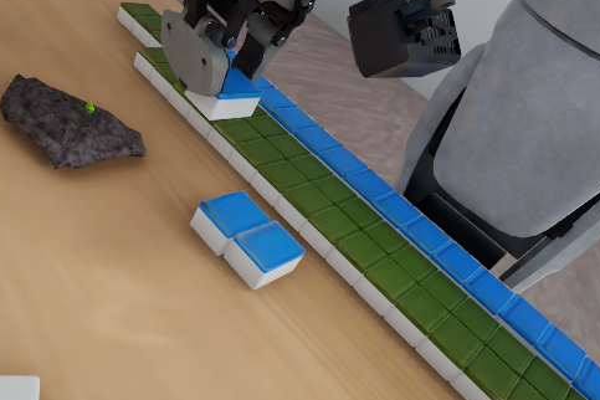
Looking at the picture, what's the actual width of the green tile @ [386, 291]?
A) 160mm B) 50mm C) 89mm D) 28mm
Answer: D
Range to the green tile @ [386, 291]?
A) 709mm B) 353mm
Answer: B
